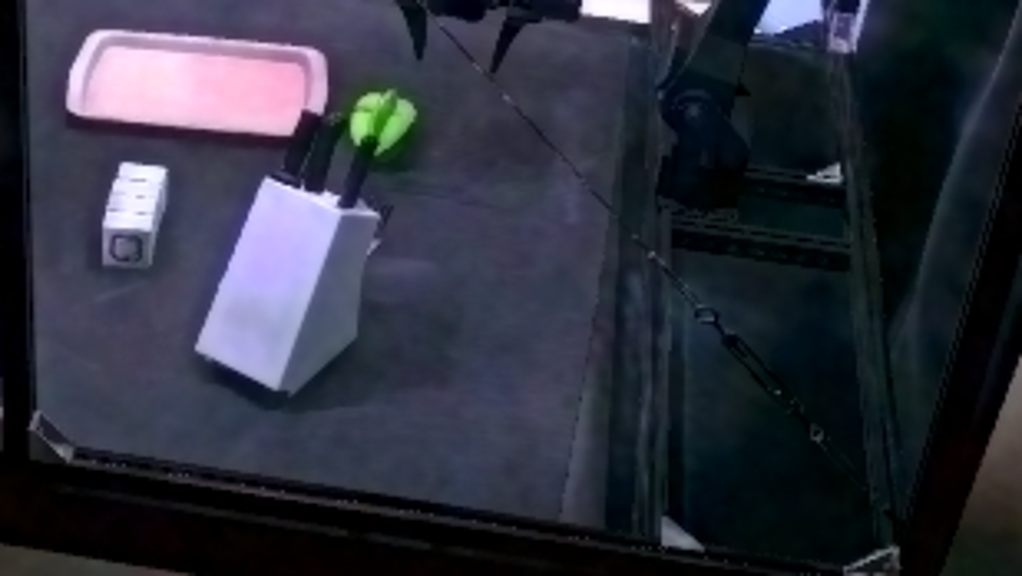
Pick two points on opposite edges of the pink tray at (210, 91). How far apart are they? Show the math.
Physical size ≈ 23.0 cm
Edges: (69, 72), (327, 95)
Size in the image = sqrt((327 - 69)^2 + (95 - 72)^2) = 259 px
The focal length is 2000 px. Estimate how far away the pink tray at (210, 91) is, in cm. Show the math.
Depth = focal length * physical size / size in the image = 2000 * 23.0 / 259 = 177.6 cm
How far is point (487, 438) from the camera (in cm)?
144.1
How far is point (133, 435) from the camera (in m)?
1.422
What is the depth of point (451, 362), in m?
1.508
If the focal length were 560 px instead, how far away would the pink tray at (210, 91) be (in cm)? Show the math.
Depth = focal length * physical size / size in the image = 560 * 23.0 / 259 = 49.7 cm
